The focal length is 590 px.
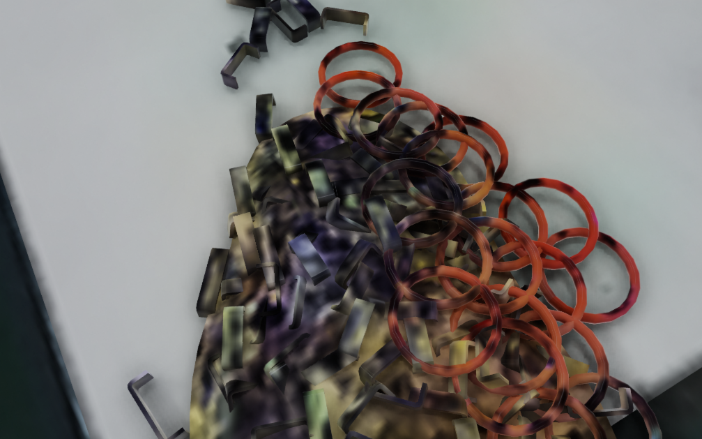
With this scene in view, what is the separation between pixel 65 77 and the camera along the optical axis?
0.566ft

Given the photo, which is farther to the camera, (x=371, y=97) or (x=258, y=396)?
(x=371, y=97)

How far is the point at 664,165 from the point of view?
0.156m

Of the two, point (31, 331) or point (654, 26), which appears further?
point (654, 26)

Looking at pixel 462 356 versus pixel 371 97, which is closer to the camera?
pixel 462 356

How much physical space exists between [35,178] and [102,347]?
0.173ft

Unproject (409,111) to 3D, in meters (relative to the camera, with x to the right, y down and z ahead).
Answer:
(0.016, -0.030, 0.165)

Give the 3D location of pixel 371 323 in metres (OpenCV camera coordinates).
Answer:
(0.004, 0.022, 0.125)

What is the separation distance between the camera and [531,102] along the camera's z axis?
16.6 centimetres

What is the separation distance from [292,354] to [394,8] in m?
0.114

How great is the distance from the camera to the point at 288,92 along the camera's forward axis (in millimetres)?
169

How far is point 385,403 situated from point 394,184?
5.2cm

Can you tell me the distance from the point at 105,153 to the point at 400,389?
10.0 cm

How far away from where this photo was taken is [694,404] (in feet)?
0.418

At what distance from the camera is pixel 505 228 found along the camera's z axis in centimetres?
13.7

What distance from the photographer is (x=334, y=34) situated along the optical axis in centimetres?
17.9

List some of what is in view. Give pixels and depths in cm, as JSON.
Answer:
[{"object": "orange-red ring", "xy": [332, 54], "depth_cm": 17.1}]

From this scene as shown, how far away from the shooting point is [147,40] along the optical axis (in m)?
0.179
